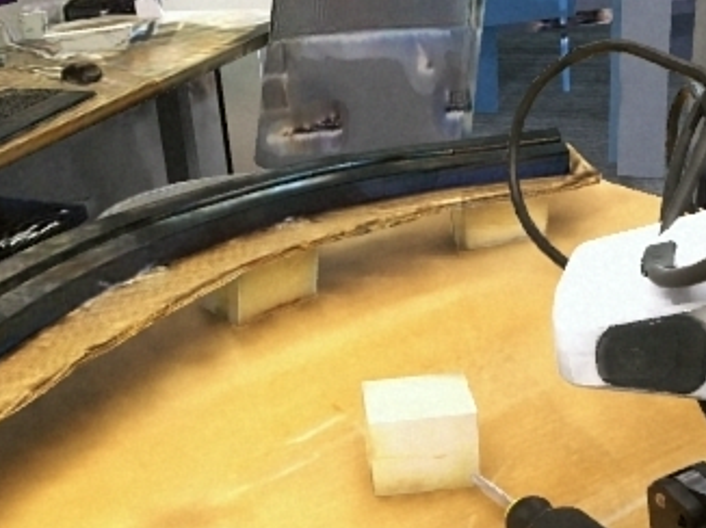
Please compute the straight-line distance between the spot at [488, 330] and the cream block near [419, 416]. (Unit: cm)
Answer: 18.7 centimetres.
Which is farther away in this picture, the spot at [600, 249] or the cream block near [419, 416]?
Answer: The cream block near [419, 416].
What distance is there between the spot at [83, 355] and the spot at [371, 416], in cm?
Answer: 17.1 centimetres.
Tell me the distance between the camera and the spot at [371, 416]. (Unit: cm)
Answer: 53.9 centimetres.
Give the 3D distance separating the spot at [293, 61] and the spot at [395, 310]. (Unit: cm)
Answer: 150.3 centimetres.
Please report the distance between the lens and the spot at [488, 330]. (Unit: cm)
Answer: 71.3 centimetres.
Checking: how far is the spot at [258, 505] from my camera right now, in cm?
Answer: 55.3 centimetres.
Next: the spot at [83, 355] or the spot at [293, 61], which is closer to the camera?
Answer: The spot at [83, 355].
